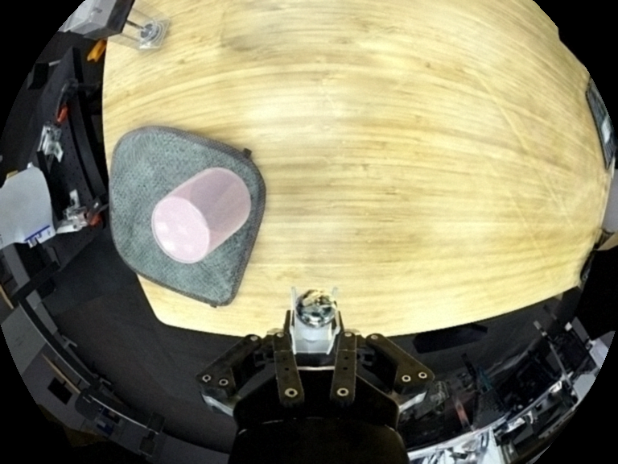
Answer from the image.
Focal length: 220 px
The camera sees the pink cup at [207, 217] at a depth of fourteen centimetres.
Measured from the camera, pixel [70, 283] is forty-one centimetres away.
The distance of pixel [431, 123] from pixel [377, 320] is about twenty-six centimetres.
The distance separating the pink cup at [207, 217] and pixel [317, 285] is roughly seventeen centimetres.
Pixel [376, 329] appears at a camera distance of thirty centimetres.
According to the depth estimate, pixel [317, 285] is twenty-seven centimetres from the camera.
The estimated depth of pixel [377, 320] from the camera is twenty-nine centimetres.
